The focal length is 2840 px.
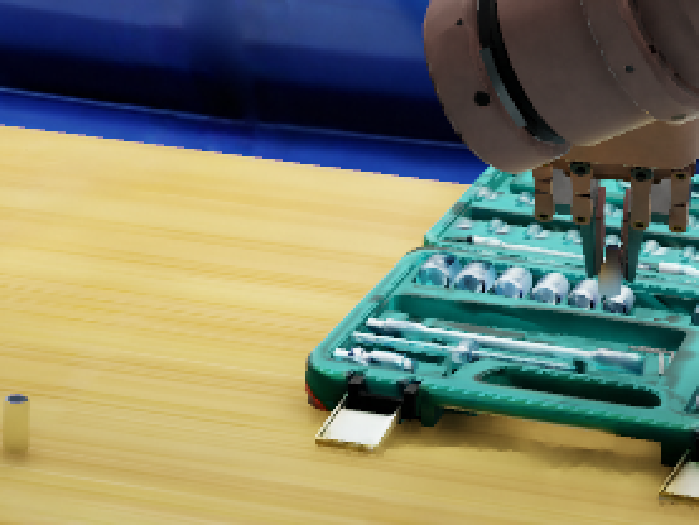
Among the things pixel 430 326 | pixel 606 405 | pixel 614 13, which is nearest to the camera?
pixel 614 13

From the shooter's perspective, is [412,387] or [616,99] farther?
[412,387]

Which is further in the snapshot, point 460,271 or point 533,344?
point 460,271

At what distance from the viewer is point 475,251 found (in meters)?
1.54

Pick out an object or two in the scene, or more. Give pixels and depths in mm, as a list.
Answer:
- universal joint (402, 364): 1379 mm
- extension bar (622, 359): 1397 mm
- small socket (13, 445): 1312 mm
- sliding bar (473, 347): 1404 mm

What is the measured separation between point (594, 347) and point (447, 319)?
0.261 feet

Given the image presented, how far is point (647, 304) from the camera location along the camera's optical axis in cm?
150.4

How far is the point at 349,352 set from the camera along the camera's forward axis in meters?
1.39

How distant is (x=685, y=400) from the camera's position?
1363mm

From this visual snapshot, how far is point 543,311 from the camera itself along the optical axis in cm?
147.2

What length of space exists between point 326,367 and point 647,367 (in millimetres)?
174

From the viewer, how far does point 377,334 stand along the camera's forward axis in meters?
1.44

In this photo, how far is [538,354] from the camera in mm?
1411

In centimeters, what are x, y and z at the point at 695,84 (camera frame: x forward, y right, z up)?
(86.4, 10.6, 5.4)

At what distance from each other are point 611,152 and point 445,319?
212 mm

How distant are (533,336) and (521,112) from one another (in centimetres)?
59.7

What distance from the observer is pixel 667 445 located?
4.356 feet

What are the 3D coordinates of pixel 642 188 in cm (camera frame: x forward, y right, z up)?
(133.2, 13.8, 3.5)
